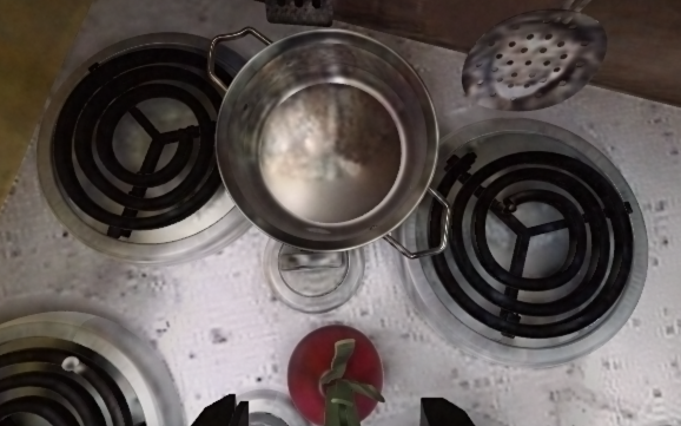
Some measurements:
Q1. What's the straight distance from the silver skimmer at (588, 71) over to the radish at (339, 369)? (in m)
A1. I get 0.150 m.

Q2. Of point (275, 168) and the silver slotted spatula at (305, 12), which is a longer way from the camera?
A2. Point (275, 168), I'd say.

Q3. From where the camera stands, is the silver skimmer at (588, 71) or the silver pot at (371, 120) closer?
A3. The silver skimmer is in front.

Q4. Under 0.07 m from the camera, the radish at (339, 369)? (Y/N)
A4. N

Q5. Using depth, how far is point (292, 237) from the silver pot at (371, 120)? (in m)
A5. Just about 0.076 m.

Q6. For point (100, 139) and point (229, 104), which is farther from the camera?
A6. Point (100, 139) is the more distant one.

